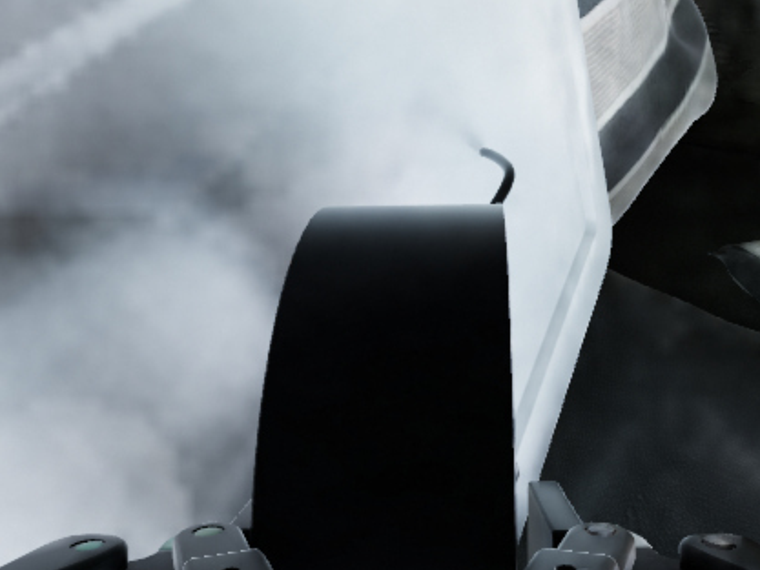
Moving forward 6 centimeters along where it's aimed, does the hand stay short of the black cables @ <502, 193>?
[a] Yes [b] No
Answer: a
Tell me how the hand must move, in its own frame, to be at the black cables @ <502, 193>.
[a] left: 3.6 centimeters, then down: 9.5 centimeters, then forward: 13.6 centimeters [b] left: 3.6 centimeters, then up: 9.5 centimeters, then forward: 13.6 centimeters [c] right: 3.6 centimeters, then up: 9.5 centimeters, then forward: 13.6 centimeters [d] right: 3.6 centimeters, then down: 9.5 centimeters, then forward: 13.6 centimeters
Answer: c
